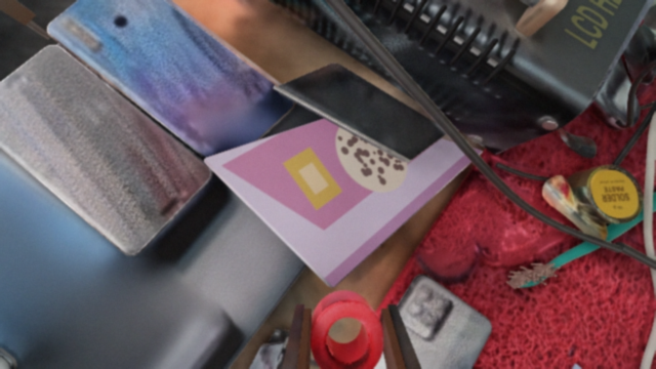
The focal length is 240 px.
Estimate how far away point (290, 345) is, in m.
0.086
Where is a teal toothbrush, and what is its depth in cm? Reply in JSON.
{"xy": [528, 276], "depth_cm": 18.9}
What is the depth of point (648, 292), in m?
0.201
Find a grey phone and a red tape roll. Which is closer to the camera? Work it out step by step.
Grey phone: pixel (96, 123), depth ~ 17.5 cm
Red tape roll: pixel (369, 335), depth ~ 9.8 cm
Compare the depths: 9.8 < 17.5
Closer to the camera: red tape roll
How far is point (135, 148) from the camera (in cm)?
17.3
